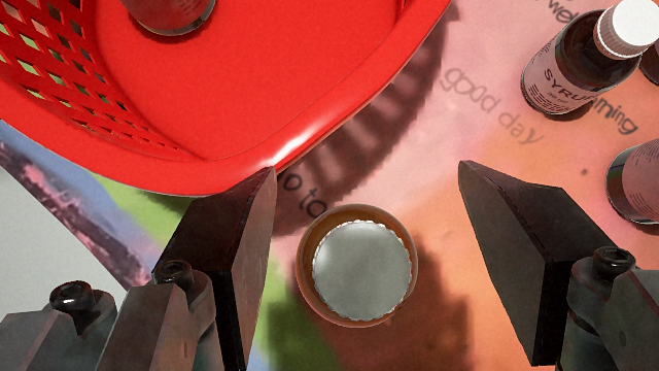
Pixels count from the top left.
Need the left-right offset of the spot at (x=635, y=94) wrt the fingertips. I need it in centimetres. Right 15.6 centimetres.
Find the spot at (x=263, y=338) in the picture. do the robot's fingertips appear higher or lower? Higher.
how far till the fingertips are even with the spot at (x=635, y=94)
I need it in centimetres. About 15.7 centimetres.
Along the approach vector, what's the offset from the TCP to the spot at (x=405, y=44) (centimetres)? About 3.5 centimetres.
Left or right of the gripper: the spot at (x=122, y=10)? Left.
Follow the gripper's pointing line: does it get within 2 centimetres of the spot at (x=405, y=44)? No.
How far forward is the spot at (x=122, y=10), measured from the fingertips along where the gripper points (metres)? About 0.177 metres.
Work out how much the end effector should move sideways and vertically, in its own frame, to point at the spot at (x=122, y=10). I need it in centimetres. Left 12.6 centimetres; up 2.2 centimetres.
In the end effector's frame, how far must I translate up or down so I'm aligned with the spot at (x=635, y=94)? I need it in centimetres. Down 1.9 centimetres.
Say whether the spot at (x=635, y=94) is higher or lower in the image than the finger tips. Higher.
